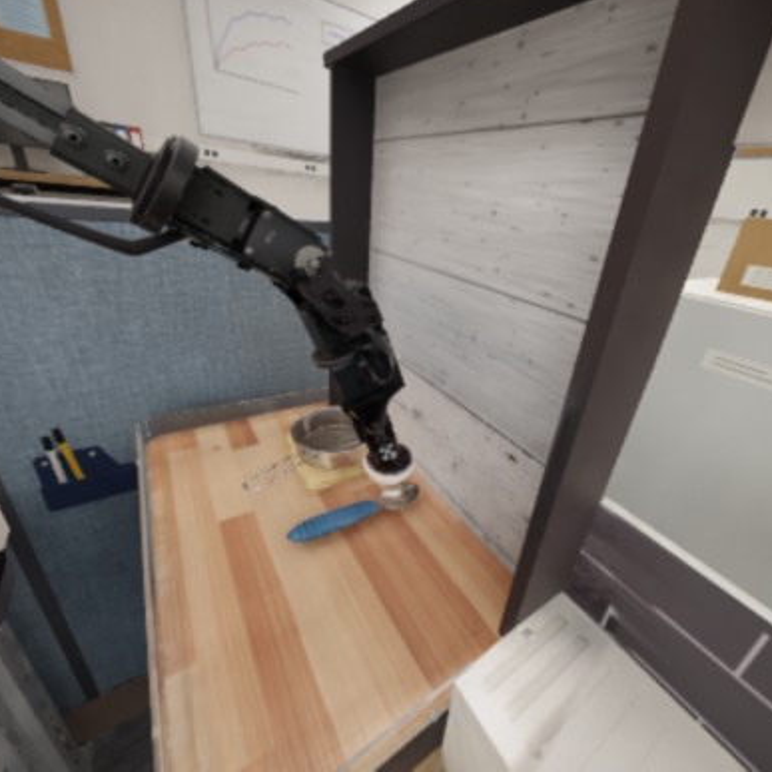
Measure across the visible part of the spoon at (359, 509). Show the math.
Real size ≈ 13.9 cm
Opposite edges: (287, 535), (420, 488)
Size in the image = sqrt((420 - 287)^2 + (535 - 488)^2) = 141 px
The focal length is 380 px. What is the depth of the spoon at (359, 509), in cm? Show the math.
Distance from the camera = focal length * real size / size in the image = 380 * 13.9 / 141 = 37.5 cm
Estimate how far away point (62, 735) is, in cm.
47.8
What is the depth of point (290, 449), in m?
0.449
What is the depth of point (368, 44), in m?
0.301
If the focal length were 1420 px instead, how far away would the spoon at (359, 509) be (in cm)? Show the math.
Distance from the camera = focal length * real size / size in the image = 1420 * 13.9 / 141 = 140.0 cm
